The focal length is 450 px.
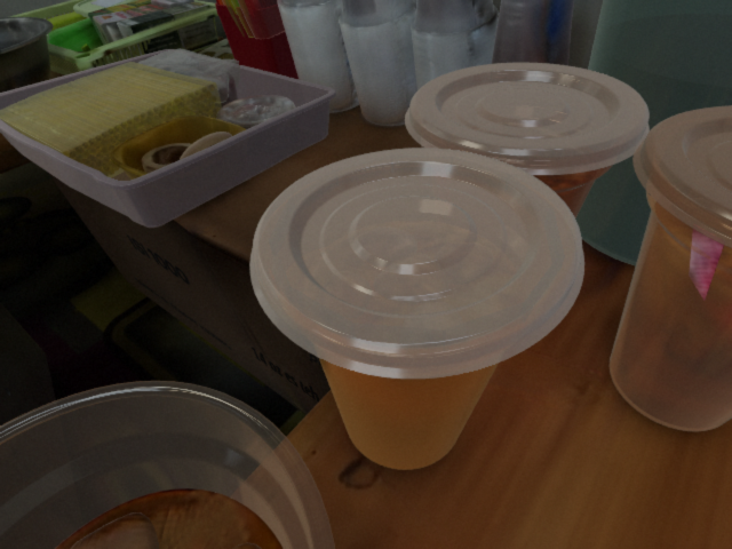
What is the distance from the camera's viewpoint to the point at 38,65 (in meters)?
0.610

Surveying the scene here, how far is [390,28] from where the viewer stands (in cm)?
48.2

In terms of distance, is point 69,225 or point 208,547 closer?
point 208,547

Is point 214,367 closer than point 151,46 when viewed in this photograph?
Yes

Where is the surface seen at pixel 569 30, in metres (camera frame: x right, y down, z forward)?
(0.180, -0.216, 0.397)

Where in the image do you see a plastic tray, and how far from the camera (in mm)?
[157, 208], 412 mm

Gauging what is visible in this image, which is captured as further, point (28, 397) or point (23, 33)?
point (23, 33)

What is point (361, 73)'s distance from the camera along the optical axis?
53.1cm

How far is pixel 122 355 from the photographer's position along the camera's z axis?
0.697 metres

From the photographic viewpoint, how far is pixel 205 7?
760mm

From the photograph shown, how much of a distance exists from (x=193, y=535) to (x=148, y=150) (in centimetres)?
49.1

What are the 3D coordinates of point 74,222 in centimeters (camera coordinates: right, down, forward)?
(-63.6, -11.4, 97.9)

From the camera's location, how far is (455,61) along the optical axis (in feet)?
1.503

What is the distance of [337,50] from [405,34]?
0.100 meters

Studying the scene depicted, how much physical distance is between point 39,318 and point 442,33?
77.8cm

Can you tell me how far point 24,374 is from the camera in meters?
0.507

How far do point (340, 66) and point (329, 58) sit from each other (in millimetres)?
17

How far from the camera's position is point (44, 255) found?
0.898m
